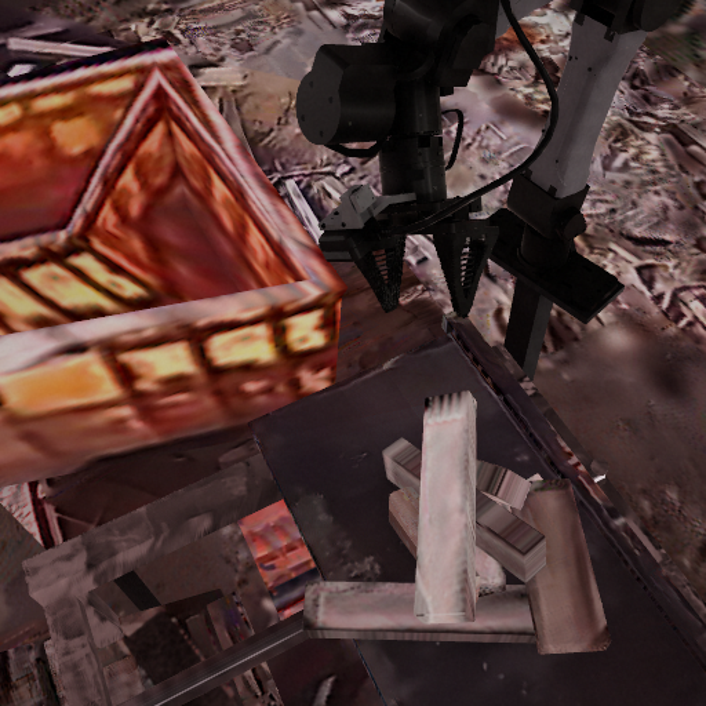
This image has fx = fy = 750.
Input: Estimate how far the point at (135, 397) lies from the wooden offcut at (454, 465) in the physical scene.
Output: 461 millimetres
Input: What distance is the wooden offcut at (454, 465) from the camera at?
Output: 736 millimetres
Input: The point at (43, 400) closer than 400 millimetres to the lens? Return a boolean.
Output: False
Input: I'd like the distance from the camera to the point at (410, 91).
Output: 619 millimetres
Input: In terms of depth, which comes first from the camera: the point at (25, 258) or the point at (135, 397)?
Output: The point at (135, 397)
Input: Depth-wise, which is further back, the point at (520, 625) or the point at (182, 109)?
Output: The point at (182, 109)
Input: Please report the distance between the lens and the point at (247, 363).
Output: 971 millimetres
